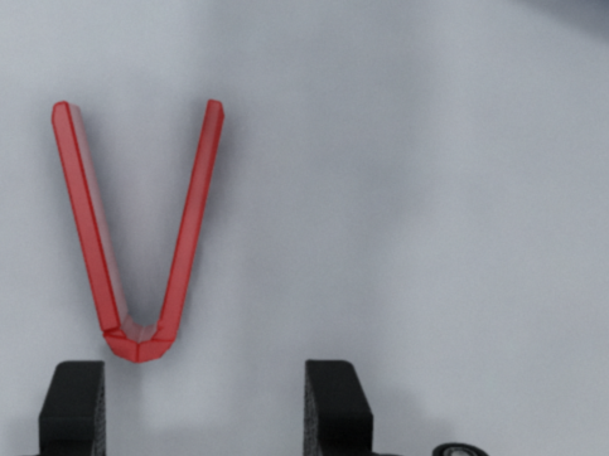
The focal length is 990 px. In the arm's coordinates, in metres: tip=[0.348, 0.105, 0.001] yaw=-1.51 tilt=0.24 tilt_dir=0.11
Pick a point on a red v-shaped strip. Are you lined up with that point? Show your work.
Red v-shaped strip: at (72, 130)
Spot straight below the gripper: (205, 358)
Error right in the image ≈ -0.026 m
Error up in the image ≈ 0.047 m
Image right, in the arm's axes = (cos(yaw), sin(yaw)) = (cos(-1.51), sin(-1.51)) = (0.061, -0.998)
Image up, in the arm's axes = (-sin(yaw), cos(yaw)) = (0.998, 0.061)
Move = error right × image right + error up × image up = -0.026 × (0.061, -0.998) + 0.047 × (0.998, 0.061) = (0.045, 0.029) m
New position = tip + move = (0.348, 0.105) + (0.045, 0.029) = (0.393, 0.134) m
Length of the move = √(0.045² + 0.029²) = 0.054 m
Lined up (within 0.02 m)? 0.054 ≥ 0.02, so no
